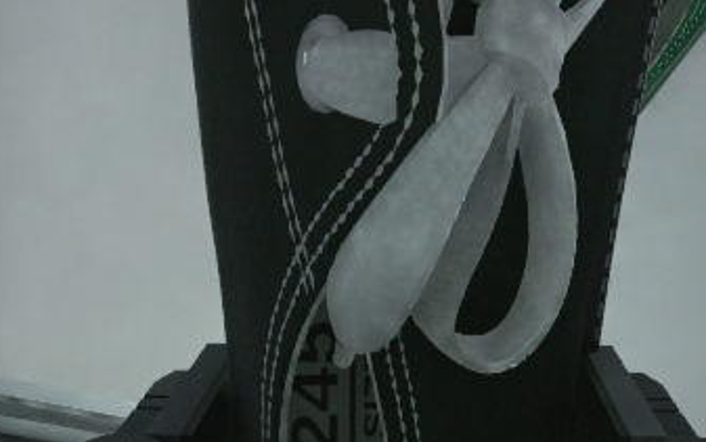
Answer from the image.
In this picture, how far from the camera is pixel (285, 237)? Reply in plain English. -> That's 10.0 centimeters.
What distance separates pixel (382, 413) from pixel (510, 352)? Reply in plain English. -> About 2.2 centimeters.
Can you tell how far pixel (510, 352) is from the camera? Reply in plain English. -> I'd say 10.6 centimeters.
